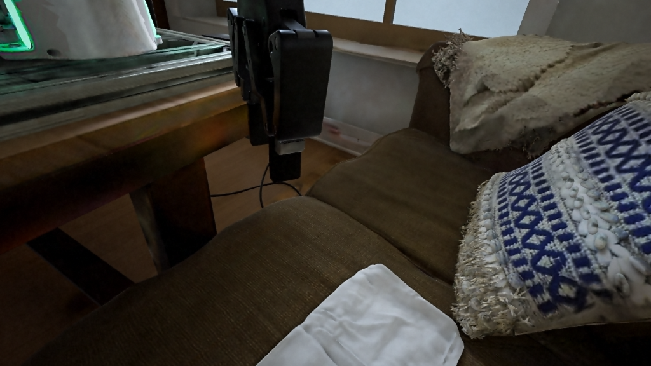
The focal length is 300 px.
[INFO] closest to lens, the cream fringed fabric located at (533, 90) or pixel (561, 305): pixel (561, 305)
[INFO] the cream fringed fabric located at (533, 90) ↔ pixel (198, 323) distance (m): 0.94
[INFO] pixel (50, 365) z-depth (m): 0.35
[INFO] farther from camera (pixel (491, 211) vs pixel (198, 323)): pixel (491, 211)
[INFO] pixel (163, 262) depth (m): 0.51
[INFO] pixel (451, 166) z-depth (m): 0.82
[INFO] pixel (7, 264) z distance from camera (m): 1.03
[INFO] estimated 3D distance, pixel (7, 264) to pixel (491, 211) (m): 1.50
